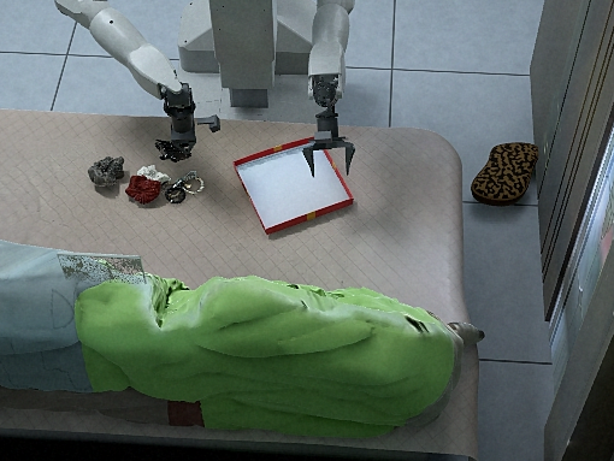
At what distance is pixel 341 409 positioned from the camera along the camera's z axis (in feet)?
8.13

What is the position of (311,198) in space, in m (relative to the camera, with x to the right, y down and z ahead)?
(0.012, -0.092, 3.095)

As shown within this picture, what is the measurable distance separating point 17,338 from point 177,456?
0.60m

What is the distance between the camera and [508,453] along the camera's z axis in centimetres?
304.7

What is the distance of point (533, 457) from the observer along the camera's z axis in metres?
3.04

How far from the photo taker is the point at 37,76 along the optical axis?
3964 mm

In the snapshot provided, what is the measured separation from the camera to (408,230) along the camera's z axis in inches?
118.93

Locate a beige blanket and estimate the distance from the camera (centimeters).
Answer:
(460, 332), 272.6 centimeters

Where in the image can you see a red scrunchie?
(147,190)

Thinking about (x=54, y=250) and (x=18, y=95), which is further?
(x=18, y=95)

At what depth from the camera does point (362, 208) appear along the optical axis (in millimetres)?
3072

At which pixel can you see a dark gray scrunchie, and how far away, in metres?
(99,176), 3.100 metres

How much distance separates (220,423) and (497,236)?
1.29 metres

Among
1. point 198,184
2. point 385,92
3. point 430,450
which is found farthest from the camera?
point 385,92

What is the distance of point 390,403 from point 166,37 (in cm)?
209.8

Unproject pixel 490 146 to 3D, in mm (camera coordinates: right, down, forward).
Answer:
(631, -289, 3738)

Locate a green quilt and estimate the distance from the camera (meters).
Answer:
(235,325), 2.289 meters

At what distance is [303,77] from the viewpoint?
141.85 inches

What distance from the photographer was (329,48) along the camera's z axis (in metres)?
2.98

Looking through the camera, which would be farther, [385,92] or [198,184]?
[385,92]

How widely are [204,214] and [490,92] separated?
4.357 ft
